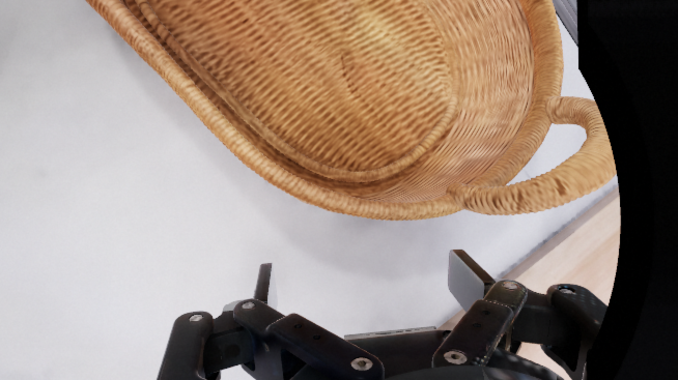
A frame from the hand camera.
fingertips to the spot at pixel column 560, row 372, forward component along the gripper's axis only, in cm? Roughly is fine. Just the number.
4
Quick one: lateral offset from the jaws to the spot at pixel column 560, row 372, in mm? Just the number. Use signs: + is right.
153
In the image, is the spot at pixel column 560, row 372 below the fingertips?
yes
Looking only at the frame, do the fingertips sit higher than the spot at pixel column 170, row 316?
yes
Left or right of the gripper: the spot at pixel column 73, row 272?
left
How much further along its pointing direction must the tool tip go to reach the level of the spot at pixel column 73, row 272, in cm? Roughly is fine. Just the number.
3
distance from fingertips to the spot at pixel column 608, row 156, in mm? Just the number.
138
